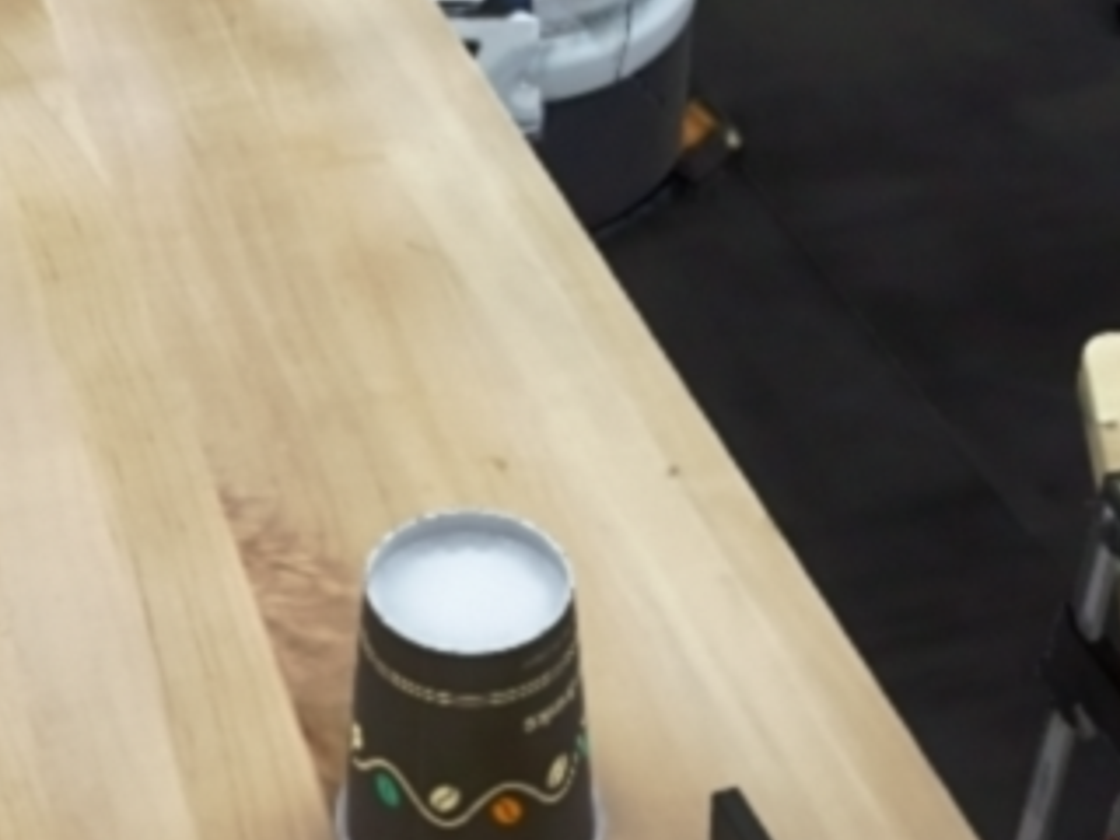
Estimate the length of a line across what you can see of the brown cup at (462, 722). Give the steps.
Physical size: about 7.1 cm
Endpoints: (350, 722), (588, 722)
Size in the image = 588 - 350 = 238 px
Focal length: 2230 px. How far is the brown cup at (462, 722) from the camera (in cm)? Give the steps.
Depth = focal length * physical size / size in the image = 2230 * 7.1 / 238 = 66.5 cm
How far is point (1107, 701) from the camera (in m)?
1.006
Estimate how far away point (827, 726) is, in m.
0.748
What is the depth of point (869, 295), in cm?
242.4
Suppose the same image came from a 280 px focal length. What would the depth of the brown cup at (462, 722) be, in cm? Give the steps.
Depth = focal length * physical size / size in the image = 280 * 7.1 / 238 = 8.4 cm
